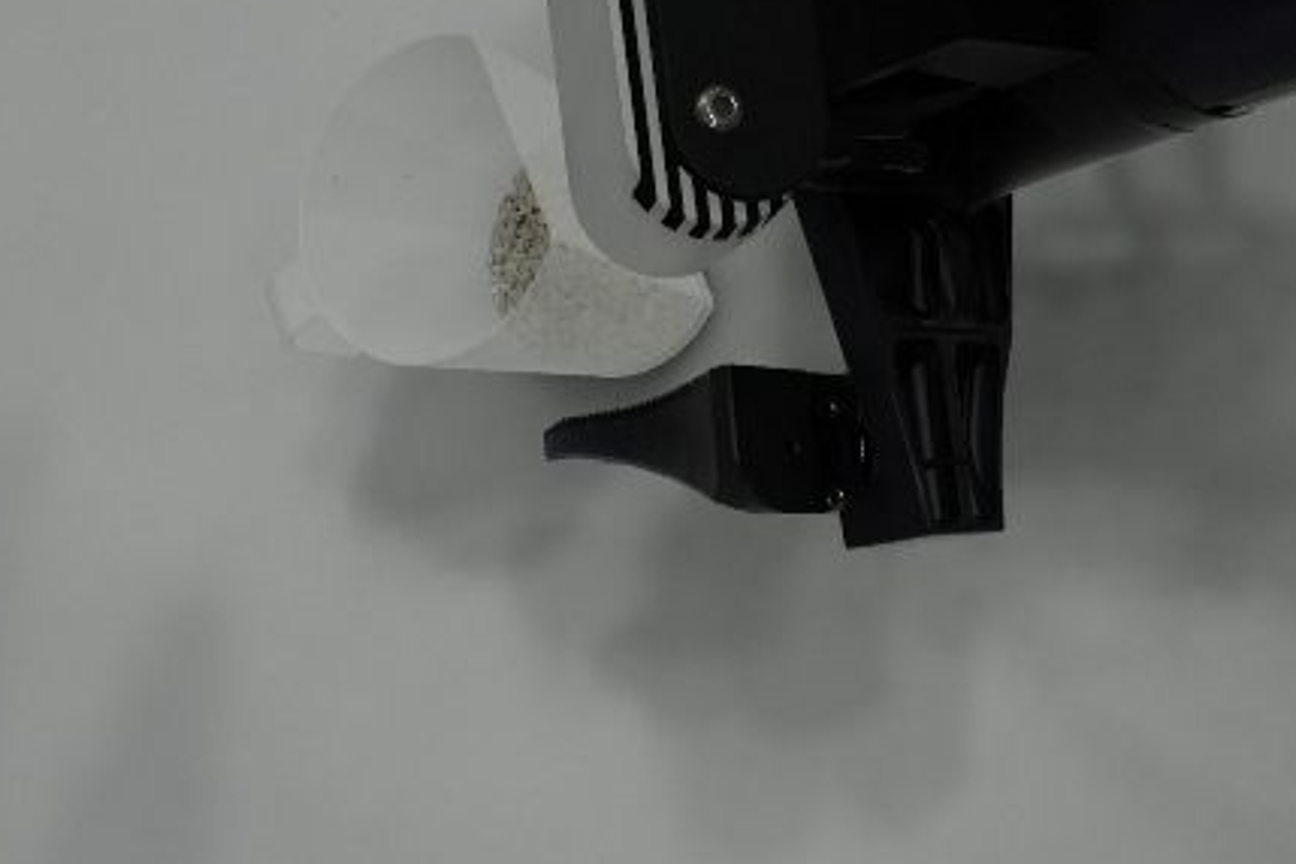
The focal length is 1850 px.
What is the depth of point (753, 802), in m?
0.430
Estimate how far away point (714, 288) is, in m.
0.441
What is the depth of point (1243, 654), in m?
0.367
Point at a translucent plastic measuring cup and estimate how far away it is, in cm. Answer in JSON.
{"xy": [391, 212], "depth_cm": 43.5}
